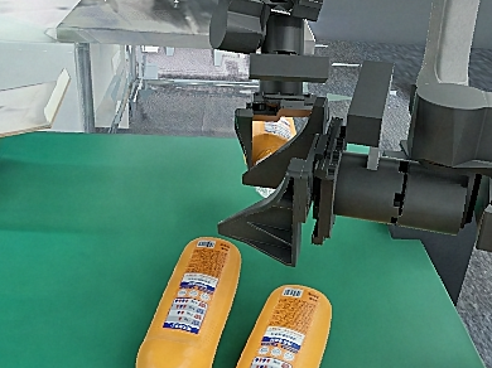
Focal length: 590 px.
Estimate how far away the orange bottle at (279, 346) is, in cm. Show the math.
True span ≈ 8.3 cm
Edge pixels: (251, 335), (319, 364)
Span in pixels = sqrt((319 - 251)^2 + (364 - 335)^2) = 74 px
Distance = focal length * true span / span in pixels = 590 * 8.3 / 74 = 66.2 cm
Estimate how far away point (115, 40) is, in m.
1.817
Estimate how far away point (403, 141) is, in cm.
107.4
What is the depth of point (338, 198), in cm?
49.6
